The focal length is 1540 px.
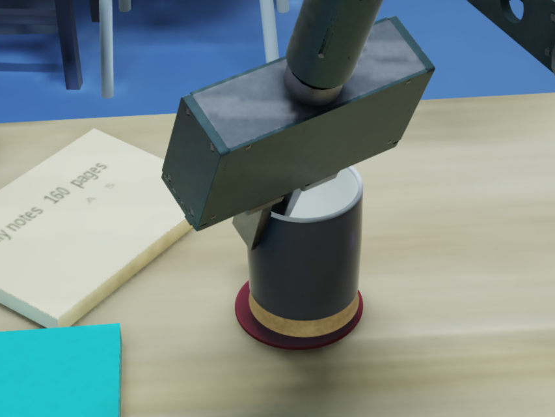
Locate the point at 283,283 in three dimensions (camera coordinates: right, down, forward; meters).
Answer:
(0.004, 0.050, 1.019)

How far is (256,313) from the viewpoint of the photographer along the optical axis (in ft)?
3.47

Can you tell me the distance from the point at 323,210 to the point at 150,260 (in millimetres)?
146

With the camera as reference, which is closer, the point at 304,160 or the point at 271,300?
the point at 304,160

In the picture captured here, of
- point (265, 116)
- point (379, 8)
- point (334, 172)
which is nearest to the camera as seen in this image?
point (379, 8)

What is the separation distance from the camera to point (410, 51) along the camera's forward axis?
0.91m

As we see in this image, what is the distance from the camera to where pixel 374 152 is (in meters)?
0.96

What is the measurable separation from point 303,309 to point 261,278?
35 millimetres

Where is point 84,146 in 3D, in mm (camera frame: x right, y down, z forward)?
(-154, -50, 1226)

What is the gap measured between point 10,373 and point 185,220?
0.657 feet

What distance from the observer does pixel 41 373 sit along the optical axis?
1.02m

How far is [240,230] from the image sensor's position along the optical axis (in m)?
1.01

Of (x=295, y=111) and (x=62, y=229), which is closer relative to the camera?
(x=295, y=111)

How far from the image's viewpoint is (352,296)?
3.438 ft

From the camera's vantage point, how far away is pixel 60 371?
1.02 m

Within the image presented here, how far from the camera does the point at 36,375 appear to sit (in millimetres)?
1014

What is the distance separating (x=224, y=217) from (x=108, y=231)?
241mm
